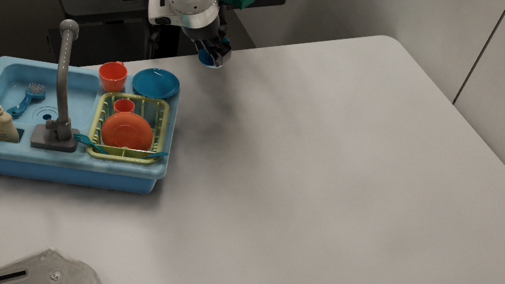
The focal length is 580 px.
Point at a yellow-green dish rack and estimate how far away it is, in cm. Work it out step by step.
Position in the image: (125, 152)
Opposite edges: (92, 122), (164, 134)
Size in the image = √((164 − 92)² + (134 − 122)²) = 73 px
Physical size ≈ 14.2 cm
Distance = focal length × physical size ÷ size in the image = 580 × 14.2 ÷ 73 = 112.8 cm
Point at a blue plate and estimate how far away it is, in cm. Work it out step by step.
Position in the image: (148, 83)
Opposite edges: (132, 83), (179, 83)
Size in the image = 179 − 132 = 47 px
Physical size ≈ 10.0 cm
Distance = focal length × physical size ÷ size in the image = 580 × 10.0 ÷ 47 = 123.4 cm
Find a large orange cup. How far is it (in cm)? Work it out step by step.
Position in the image: (113, 81)
Opposite edges: (99, 76), (126, 76)
Size in the image = 126 − 99 = 27 px
Physical size ≈ 5.4 cm
Distance = focal length × physical size ÷ size in the image = 580 × 5.4 ÷ 27 = 116.0 cm
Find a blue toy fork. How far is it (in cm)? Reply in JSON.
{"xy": [85, 141], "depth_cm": 108.0}
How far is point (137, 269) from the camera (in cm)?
104.6
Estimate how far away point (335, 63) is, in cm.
158.9
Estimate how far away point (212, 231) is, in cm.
113.2
